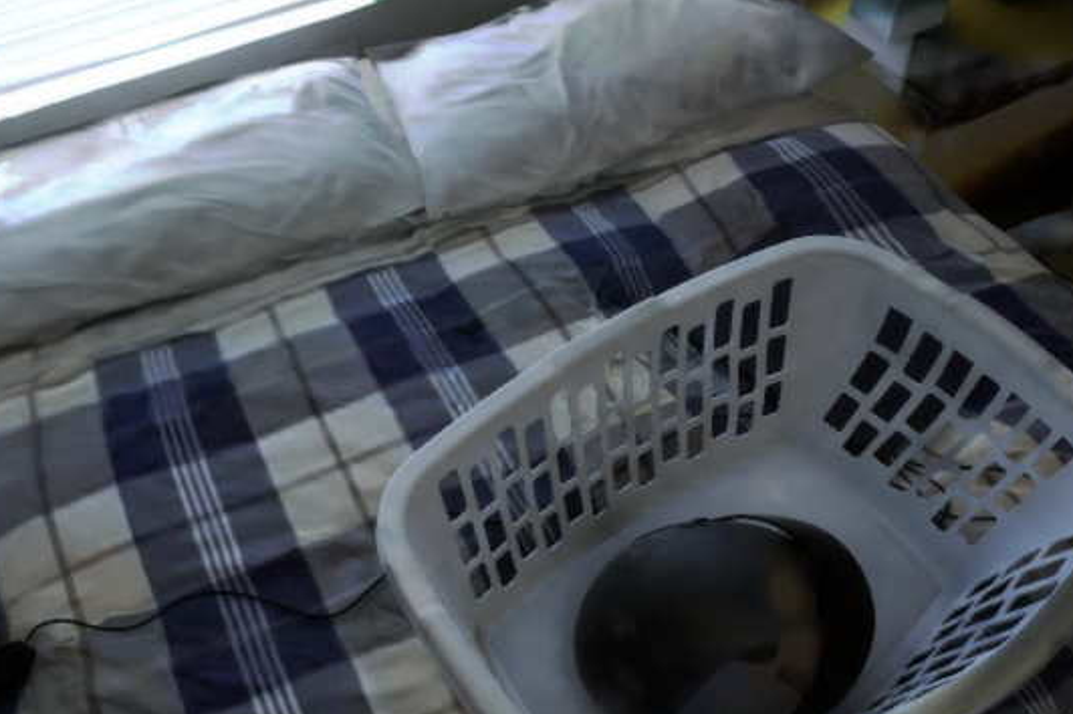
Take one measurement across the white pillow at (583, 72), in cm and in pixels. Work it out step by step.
Actual size ≈ 67.9 cm
Opposite edges: (407, 135), (792, 0)
Size in pixels = √((792 - 407)² + (135 - 0)²) = 408 px
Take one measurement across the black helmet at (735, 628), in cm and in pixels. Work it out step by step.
Actual size ≈ 27.7 cm
Opposite edges: (577, 669), (871, 595)
Size in pixels = √((871 - 577)² + (669 - 595)²) = 303 px
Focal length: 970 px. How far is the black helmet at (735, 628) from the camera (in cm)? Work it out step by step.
Distance = focal length · actual size / size in pixels = 970 · 27.7 / 303 = 88.7 cm
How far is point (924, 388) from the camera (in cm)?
97.2
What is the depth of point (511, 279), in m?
1.282
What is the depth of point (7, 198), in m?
1.337
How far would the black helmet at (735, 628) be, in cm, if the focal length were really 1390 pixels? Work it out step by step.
Distance = focal length · actual size / size in pixels = 1390 · 27.7 / 303 = 127.1 cm
